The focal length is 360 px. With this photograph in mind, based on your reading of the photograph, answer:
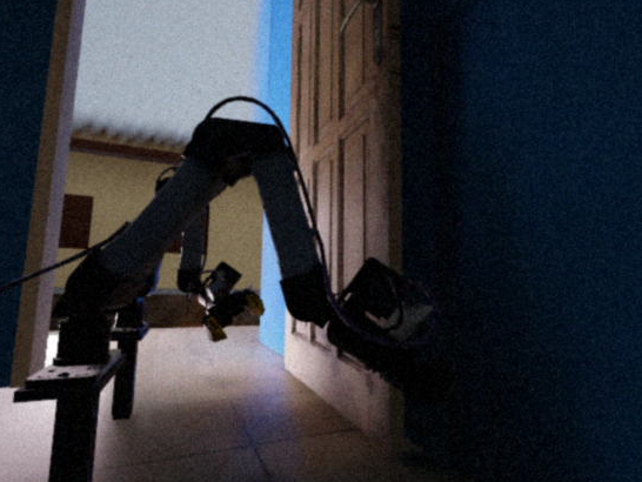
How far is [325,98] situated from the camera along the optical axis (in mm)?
1162

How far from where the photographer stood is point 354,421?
841 millimetres

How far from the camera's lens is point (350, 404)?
863 millimetres

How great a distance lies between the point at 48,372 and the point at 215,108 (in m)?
0.404

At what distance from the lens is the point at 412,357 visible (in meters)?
0.504

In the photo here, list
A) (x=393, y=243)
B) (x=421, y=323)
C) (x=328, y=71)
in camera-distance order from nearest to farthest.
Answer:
(x=421, y=323) → (x=393, y=243) → (x=328, y=71)

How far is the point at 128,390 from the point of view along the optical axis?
3.016 feet

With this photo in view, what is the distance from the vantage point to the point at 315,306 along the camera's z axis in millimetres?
467

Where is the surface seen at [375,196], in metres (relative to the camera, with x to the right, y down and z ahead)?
(0.120, -0.096, 0.794)

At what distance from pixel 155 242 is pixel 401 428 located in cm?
56.2

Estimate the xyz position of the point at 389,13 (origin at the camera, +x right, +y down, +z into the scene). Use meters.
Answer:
(0.150, -0.492, 0.783)

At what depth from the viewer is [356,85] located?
93.0 cm

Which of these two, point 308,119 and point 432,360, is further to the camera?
point 308,119

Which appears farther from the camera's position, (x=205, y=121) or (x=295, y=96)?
(x=295, y=96)

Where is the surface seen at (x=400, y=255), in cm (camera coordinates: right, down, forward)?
(16.2, 3.0, 73.8)

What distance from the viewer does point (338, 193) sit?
1.003 metres

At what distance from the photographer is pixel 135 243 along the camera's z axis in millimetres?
515

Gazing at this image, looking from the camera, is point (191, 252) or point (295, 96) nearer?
point (191, 252)

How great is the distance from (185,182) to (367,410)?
1.962ft

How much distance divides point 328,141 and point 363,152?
243mm

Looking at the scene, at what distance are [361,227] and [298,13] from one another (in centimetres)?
112.3

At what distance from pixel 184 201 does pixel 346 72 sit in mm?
701

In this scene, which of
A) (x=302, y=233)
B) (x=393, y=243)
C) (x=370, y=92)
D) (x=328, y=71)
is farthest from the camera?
(x=328, y=71)
